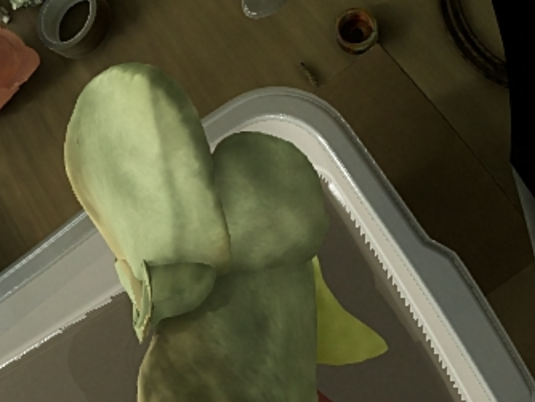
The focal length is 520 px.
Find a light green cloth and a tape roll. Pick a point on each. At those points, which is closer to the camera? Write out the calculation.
Light green cloth: pixel (138, 178), depth ≈ 19.8 cm
Tape roll: pixel (48, 24), depth ≈ 64.7 cm
Depths: 19.8 < 64.7
Closer: light green cloth
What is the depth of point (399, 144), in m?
0.286
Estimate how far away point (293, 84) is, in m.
0.577
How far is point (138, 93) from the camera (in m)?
0.188
